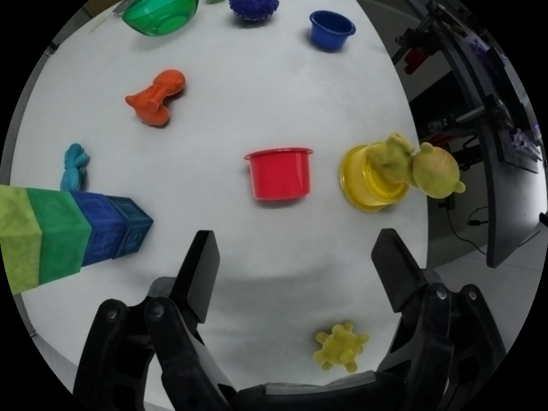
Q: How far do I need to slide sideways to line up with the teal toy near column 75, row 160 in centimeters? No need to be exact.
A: 33 cm to the left
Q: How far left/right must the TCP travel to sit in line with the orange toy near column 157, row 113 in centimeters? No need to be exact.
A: 16 cm to the left
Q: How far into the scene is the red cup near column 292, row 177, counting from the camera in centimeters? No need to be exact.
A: 16 cm
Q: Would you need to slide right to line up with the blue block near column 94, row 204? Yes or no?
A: no
